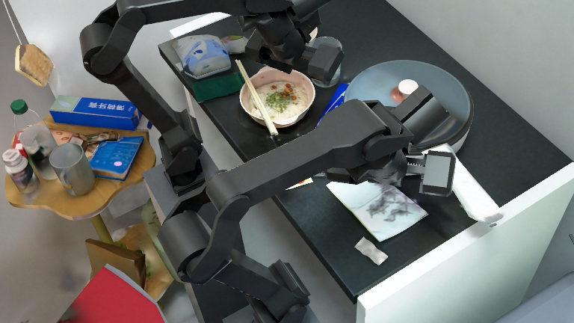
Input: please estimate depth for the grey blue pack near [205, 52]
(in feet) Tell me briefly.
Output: Approximately 4.7 ft.
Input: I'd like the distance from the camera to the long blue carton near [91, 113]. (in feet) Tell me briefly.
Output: About 5.1 ft.
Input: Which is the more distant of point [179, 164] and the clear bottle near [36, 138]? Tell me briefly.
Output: The clear bottle near [36, 138] is the more distant one.
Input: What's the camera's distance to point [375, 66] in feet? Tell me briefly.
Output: The depth is 4.2 ft.
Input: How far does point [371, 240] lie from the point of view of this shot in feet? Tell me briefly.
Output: Estimated at 3.8 ft.
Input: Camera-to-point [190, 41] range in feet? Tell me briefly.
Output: Depth: 4.8 ft.
